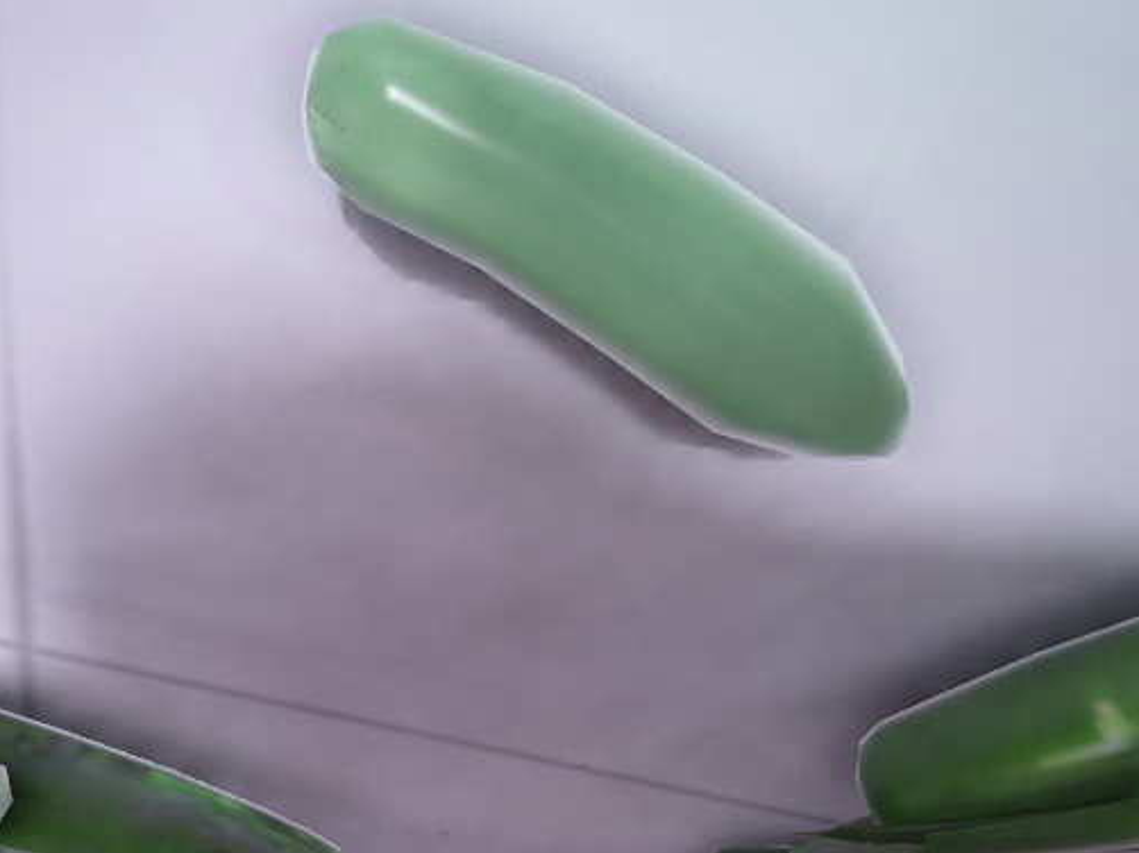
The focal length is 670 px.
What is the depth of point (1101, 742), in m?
0.073
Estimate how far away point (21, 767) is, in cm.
9.3
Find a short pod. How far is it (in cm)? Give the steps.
Position in the image: (727, 355)
Edge pixels: (316, 47), (911, 425)
Span in the image = sqrt((911 - 316)^2 + (425 - 47)^2) = 705 px
Actual span: about 4.9 cm
Depth = focal length * actual span / span in the image = 670 * 4.9 / 705 = 4.7 cm
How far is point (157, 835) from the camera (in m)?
0.097
